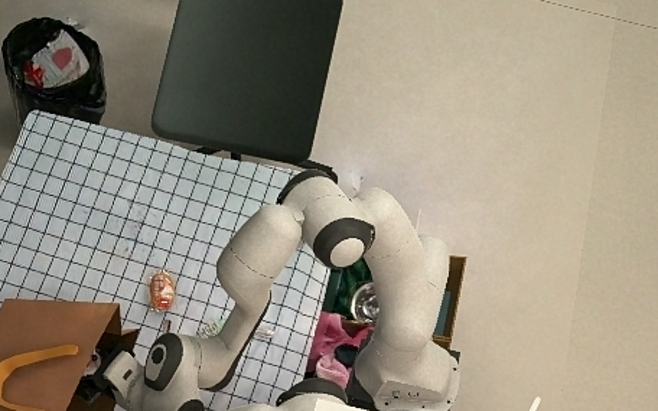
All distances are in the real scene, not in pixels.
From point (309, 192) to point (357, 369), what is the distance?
0.64 metres

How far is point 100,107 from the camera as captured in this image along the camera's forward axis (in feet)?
15.71

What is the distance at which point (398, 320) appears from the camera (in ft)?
11.89

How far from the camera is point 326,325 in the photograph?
456.7 cm

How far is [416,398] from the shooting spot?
12.955 feet

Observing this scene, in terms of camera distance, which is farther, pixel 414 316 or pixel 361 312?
pixel 361 312

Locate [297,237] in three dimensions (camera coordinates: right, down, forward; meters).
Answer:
(-0.056, 0.058, 3.432)

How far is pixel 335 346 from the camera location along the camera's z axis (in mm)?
4544

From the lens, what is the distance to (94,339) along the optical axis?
3.67 m

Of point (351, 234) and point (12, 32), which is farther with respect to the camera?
point (12, 32)

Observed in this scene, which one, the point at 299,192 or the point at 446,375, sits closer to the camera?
the point at 299,192

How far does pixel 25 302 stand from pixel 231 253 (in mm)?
597

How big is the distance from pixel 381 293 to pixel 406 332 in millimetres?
88

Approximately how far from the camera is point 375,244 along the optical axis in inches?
138.42

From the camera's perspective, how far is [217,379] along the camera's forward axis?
3.59 m

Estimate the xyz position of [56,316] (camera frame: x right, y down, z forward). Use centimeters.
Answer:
(-54.3, 22.2, 376.1)

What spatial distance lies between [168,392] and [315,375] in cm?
102.3

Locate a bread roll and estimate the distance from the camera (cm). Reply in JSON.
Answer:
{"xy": [159, 286], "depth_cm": 399.4}
